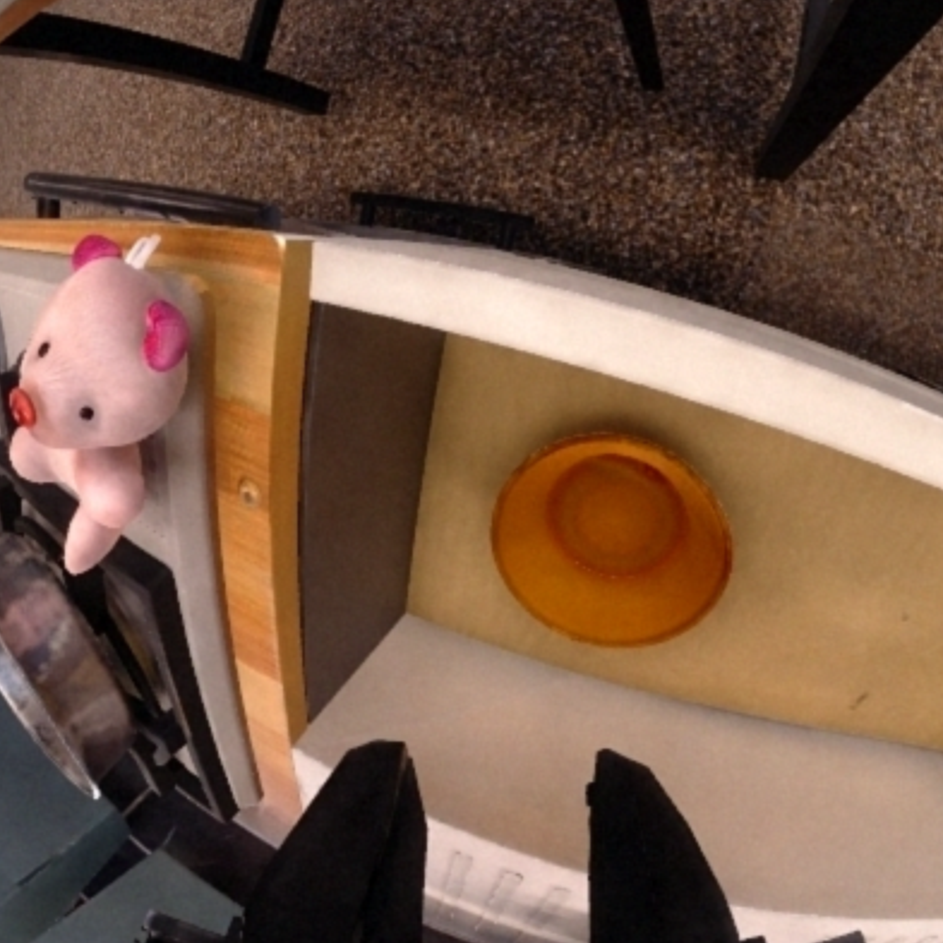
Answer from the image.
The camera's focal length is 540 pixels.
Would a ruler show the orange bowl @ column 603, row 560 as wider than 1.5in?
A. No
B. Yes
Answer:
B
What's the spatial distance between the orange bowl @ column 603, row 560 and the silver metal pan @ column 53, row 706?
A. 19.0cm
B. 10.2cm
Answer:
A
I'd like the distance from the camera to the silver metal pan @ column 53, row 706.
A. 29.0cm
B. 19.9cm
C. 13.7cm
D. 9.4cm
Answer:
D
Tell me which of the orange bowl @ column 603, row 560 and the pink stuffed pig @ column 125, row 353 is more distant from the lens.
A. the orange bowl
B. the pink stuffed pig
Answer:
A
